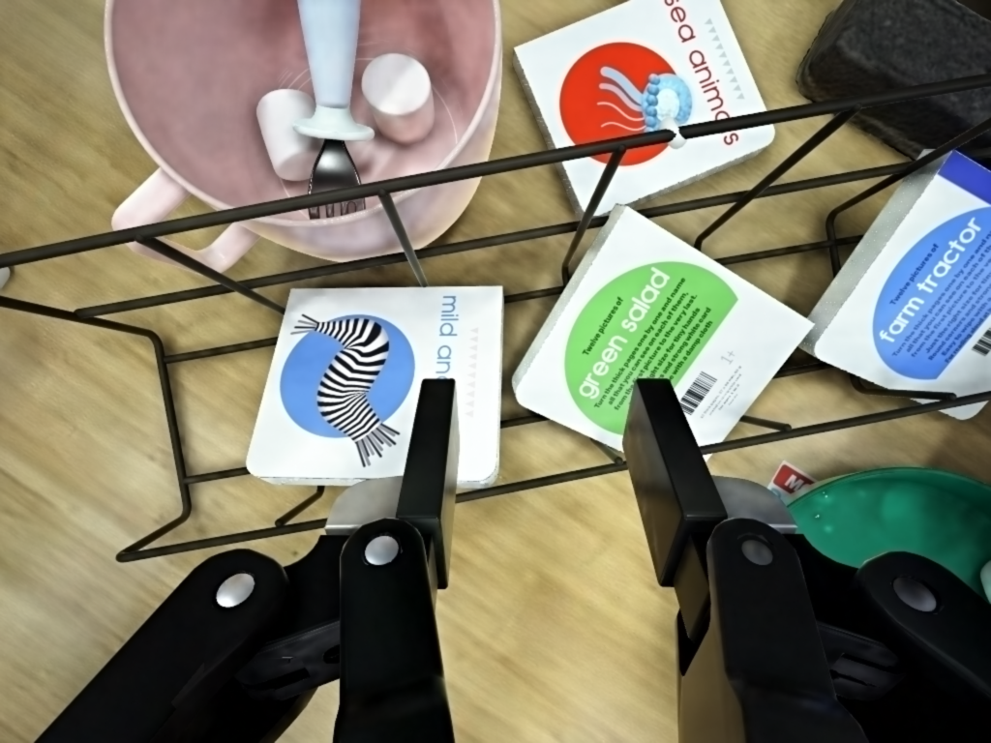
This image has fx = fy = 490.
end effector to the black wire rack at (848, 104) axial:
6.5 cm
end effector to the white cylinder at (401, 75) axial:
15.4 cm
end effector to the spot at pixel (725, 328) axial:
8.9 cm
end effector to the spot at pixel (517, 584) axial:
4.6 cm
end effector to the spot at pixel (335, 146) axial:
13.4 cm
gripper lateral delta to the black wire rack at (848, 104):
right by 8.6 cm
L/R of the white cylinder at (401, 75) w.r.t. gripper:
left
